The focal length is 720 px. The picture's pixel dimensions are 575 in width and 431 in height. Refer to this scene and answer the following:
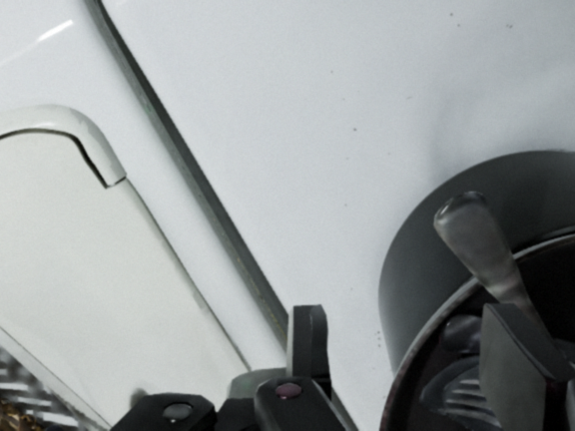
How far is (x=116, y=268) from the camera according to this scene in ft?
1.47

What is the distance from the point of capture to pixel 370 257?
1.529 ft

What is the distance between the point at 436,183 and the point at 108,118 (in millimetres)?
201

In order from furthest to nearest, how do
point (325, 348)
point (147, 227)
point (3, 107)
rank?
point (147, 227) > point (3, 107) > point (325, 348)

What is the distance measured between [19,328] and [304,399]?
1.287 feet

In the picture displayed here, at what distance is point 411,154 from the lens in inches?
17.25

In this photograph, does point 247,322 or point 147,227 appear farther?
point 247,322

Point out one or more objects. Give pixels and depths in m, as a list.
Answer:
- table knife (468,212): 0.272 m

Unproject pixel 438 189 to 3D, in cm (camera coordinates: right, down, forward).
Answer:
(8.9, -1.6, 42.9)

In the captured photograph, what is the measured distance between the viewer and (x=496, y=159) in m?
0.42

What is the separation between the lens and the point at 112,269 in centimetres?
44.9

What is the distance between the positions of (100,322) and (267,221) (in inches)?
4.96

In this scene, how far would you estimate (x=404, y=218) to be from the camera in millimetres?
455

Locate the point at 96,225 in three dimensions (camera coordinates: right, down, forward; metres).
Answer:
(-0.116, 0.006, 0.437)

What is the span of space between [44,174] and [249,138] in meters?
0.12

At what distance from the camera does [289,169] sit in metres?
0.44

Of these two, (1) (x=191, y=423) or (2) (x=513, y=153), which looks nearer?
(1) (x=191, y=423)

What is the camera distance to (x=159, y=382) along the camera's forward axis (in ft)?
1.60
